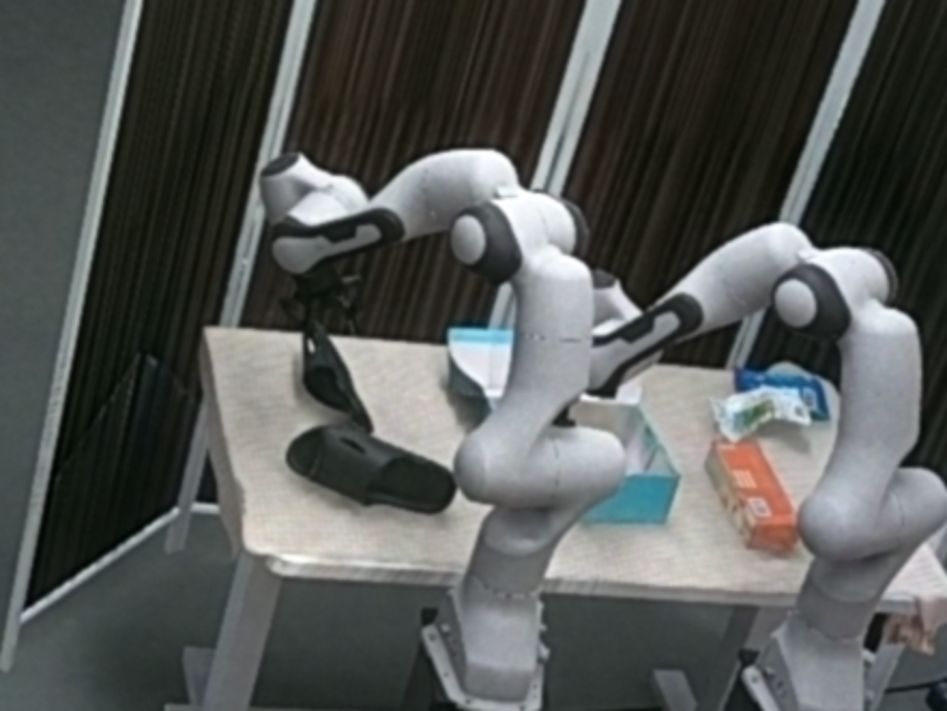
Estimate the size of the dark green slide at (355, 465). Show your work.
Real span ≈ 27.0 cm
Opposite edges: (292, 440), (449, 504)
Span in pixels = sqrt((449 - 292)^2 + (504 - 440)^2) = 170 px
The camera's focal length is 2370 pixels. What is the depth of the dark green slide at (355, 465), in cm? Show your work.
Depth = focal length * real span / span in pixels = 2370 * 27.0 / 170 = 376.4 cm
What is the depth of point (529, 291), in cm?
327.6
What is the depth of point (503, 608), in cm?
339.7
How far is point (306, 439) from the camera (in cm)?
373.2
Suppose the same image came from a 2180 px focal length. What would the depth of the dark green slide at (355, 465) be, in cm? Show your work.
Depth = focal length * real span / span in pixels = 2180 * 27.0 / 170 = 346.2 cm
